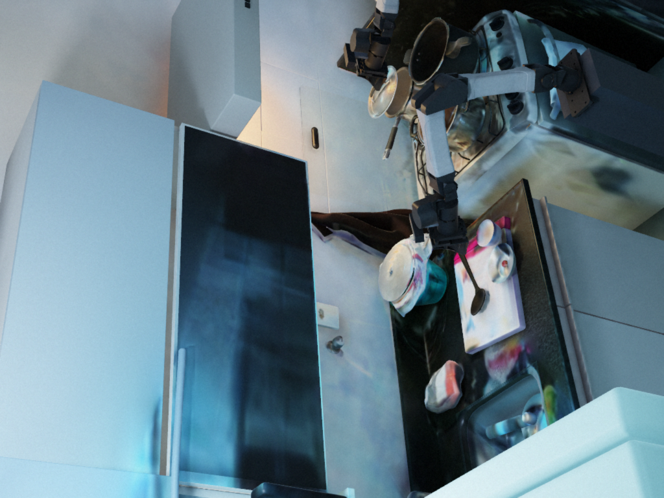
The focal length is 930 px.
point-to-point distance the small white cup located at (487, 235)–the point at (84, 181):
1.16 m.
point-to-point distance the point at (189, 211)–the point at (343, 469):
0.83 m.
point-to-point distance the point at (465, 19)–the point at (475, 441):
1.51 m.
point-to-point distance the point at (79, 102)–the point at (463, 248):
1.10 m.
camera distance difference the point at (475, 441) vs the point at (79, 102):
0.37 m.
depth to the small white cup located at (487, 235):
2.68 m.
the point at (465, 19) depth:
3.30 m.
